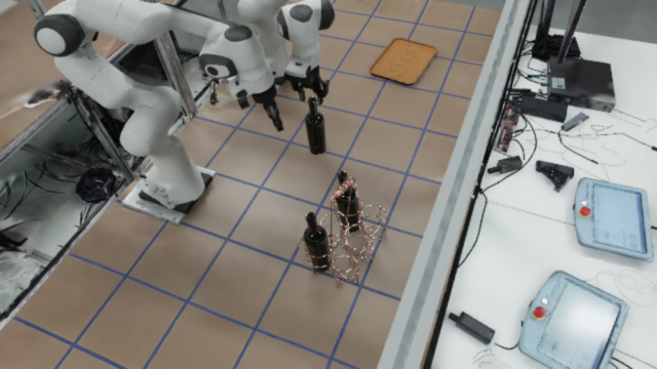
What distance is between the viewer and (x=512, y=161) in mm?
1764

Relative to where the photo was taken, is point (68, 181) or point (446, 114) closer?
point (446, 114)

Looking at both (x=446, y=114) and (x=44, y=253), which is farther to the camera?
(x=44, y=253)

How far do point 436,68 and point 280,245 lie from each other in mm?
1110

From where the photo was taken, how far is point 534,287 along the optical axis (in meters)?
1.470

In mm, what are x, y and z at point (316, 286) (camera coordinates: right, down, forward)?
(-36, 315, 1428)

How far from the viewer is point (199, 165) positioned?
1783mm

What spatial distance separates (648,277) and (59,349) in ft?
5.956

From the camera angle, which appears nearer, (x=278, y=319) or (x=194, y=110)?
(x=278, y=319)

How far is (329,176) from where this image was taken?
170.7cm

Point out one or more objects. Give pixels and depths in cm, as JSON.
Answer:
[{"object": "brown wooden tray", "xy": [400, 70], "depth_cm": 207.4}, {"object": "teach pendant", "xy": [613, 229], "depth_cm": 154.8}, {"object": "black wine bottle", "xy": [312, 124], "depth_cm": 165.3}, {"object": "copper wire wine basket", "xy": [338, 194], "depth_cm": 123.7}]

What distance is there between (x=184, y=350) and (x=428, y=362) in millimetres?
1183

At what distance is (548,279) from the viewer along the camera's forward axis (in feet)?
4.739

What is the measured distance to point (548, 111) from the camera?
1924mm

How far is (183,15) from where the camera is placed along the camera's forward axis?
4.125ft

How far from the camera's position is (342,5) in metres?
2.458

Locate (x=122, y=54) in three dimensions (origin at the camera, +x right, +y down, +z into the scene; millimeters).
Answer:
(-1041, -657, 2340)

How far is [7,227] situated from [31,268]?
0.385m
